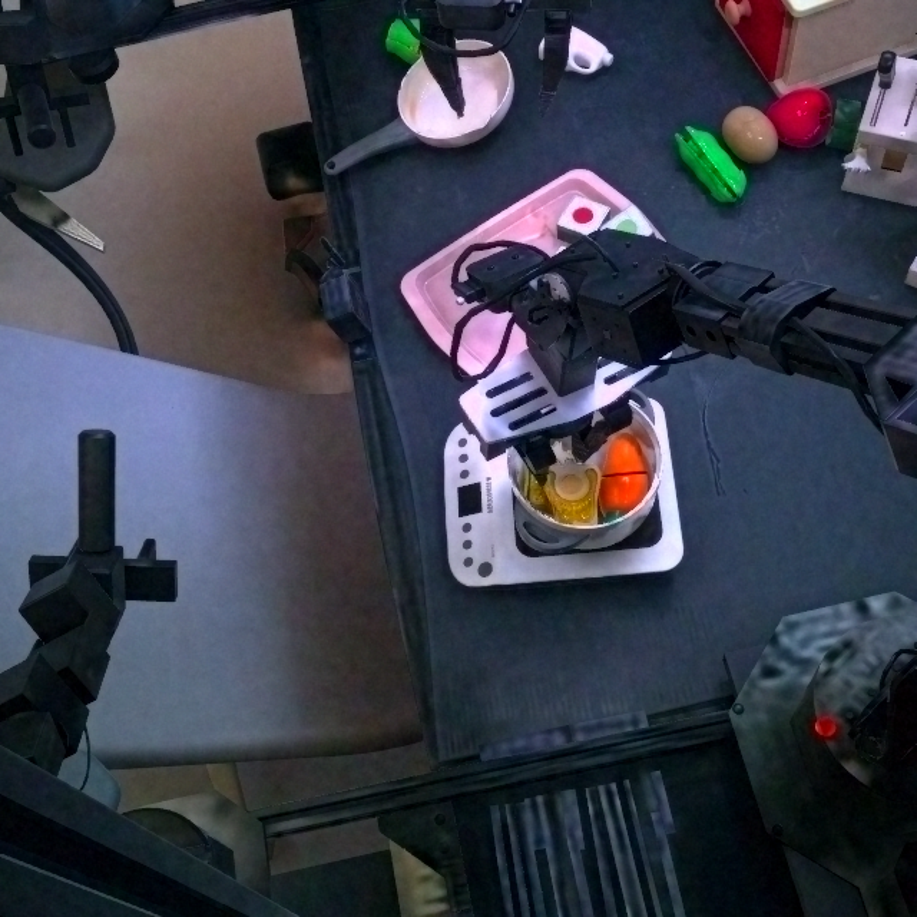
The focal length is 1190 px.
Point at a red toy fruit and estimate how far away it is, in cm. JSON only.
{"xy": [805, 109], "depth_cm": 107.2}
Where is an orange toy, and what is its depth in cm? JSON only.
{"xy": [634, 462], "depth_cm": 90.7}
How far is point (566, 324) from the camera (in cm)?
74.3
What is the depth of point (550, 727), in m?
0.89
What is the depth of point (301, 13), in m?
1.28
